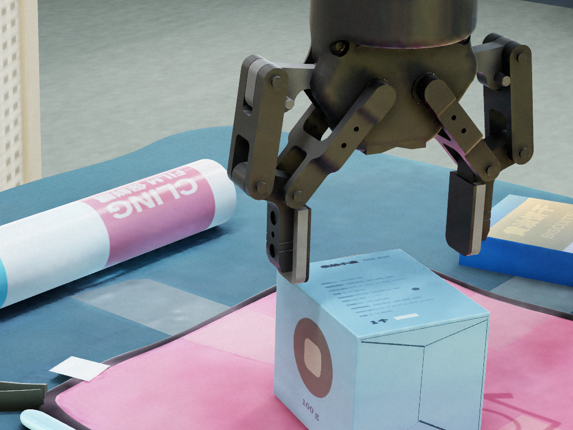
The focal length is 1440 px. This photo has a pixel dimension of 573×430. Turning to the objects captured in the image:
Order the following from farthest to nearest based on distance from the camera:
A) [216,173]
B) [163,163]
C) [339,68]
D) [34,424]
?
[163,163], [216,173], [34,424], [339,68]

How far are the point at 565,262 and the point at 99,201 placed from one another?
0.290 metres

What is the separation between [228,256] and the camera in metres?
0.924

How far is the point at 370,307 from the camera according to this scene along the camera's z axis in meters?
0.669

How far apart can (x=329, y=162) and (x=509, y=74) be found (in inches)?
3.91

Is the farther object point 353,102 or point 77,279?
point 77,279

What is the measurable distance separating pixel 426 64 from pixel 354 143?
0.049 metres

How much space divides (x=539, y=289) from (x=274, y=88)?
0.334 m

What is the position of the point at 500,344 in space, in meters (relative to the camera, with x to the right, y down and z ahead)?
(0.120, 0.072, 0.802)

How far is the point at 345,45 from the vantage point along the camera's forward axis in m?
0.626

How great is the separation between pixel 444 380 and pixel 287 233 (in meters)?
0.103

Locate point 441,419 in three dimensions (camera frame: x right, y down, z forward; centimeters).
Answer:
(7.3, 9.6, 67.7)

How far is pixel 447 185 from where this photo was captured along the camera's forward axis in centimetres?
106.5

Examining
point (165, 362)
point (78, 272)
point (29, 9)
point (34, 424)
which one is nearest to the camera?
point (34, 424)

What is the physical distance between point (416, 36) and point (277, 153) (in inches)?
3.09

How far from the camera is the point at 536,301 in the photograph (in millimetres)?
870

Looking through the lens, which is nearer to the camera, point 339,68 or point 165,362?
point 339,68

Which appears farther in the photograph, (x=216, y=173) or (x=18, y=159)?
(x=18, y=159)

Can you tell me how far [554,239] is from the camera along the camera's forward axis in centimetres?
90.4

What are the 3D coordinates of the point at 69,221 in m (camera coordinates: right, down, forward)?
(-0.130, 0.004, 0.856)

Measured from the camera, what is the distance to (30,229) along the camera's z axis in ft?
2.750

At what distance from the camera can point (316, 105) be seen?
645mm

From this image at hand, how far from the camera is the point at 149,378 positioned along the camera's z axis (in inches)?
29.60
